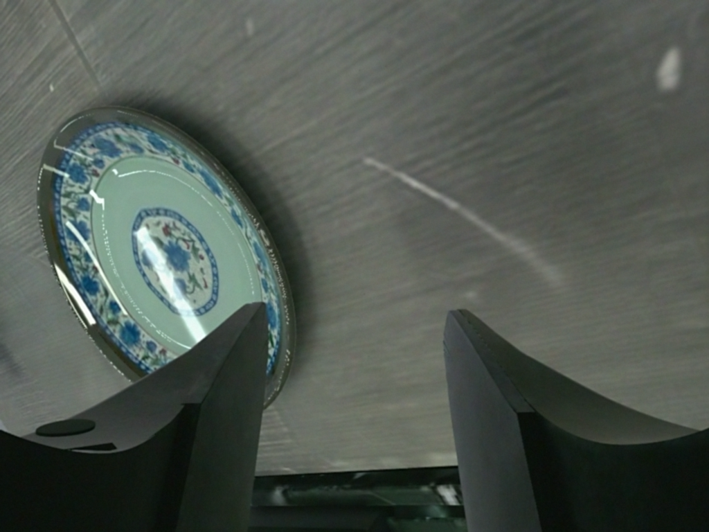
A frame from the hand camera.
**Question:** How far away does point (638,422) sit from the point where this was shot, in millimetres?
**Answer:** 79 mm or so.

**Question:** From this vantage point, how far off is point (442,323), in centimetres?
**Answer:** 23.0 cm or so.

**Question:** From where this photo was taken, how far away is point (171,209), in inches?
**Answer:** Roughly 10.8 in.

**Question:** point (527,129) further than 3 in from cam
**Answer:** Yes.

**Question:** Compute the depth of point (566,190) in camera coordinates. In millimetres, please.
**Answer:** It's 187 mm away.

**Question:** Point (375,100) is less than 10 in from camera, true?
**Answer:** Yes.

